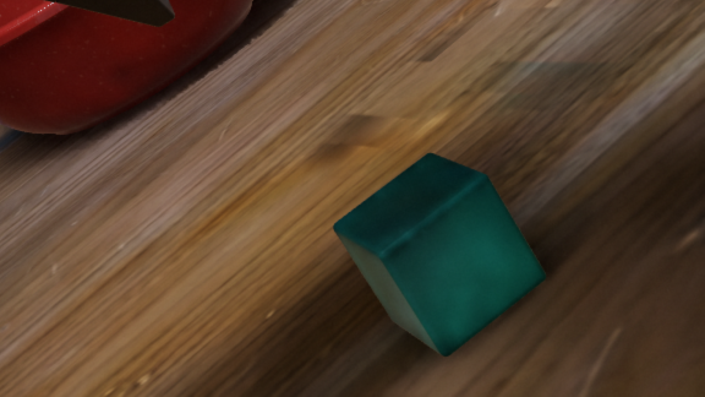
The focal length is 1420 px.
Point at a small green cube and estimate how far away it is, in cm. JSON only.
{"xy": [451, 268], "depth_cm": 25.8}
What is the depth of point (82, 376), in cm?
34.6
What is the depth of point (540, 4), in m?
0.393
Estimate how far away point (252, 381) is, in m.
0.296
